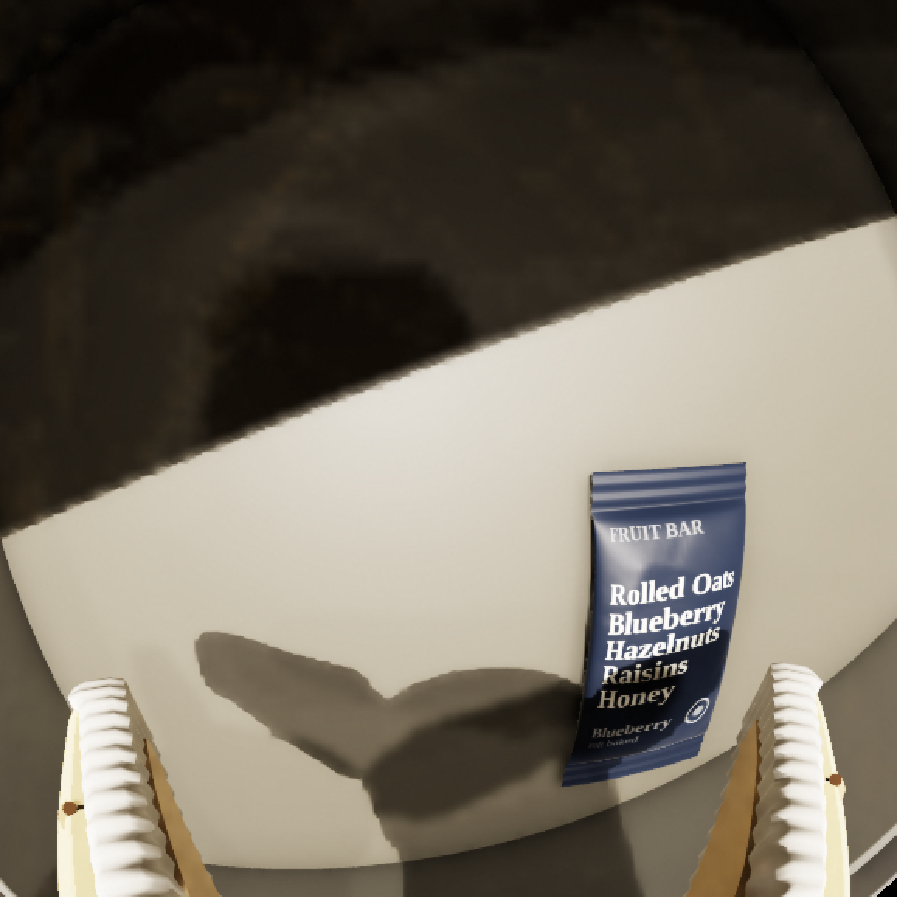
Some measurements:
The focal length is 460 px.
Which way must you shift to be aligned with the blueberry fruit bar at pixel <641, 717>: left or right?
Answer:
right
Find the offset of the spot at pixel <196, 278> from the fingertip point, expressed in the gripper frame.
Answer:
left: 9 cm, then up: 11 cm, then forward: 6 cm
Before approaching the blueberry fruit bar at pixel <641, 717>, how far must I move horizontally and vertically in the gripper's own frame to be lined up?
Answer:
right: 7 cm, then down: 3 cm
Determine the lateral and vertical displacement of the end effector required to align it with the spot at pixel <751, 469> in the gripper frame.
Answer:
right: 11 cm, then up: 5 cm
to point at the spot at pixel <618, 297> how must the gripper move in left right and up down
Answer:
right: 6 cm, then up: 11 cm
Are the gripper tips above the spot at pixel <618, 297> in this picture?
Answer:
no
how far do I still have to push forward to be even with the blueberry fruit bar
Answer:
1 cm
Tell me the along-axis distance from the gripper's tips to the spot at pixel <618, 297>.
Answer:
6 cm
